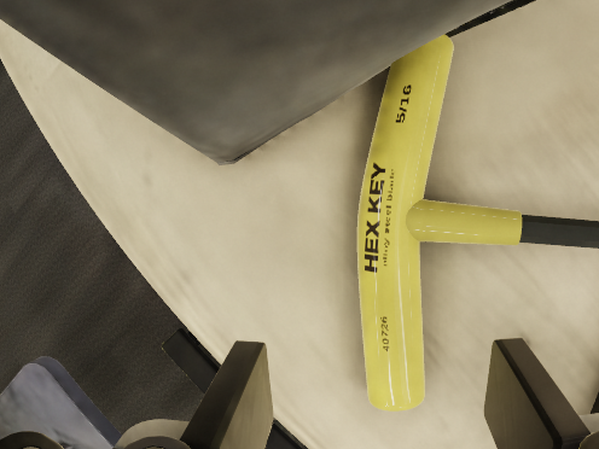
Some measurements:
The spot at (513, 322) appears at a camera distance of 146 millimeters.
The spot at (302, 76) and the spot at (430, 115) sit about 47 millimeters from each other.
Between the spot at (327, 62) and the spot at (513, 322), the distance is 115 millimeters.
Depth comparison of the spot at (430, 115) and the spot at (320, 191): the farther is the spot at (320, 191).
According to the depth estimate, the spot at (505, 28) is 143 millimeters from the camera.
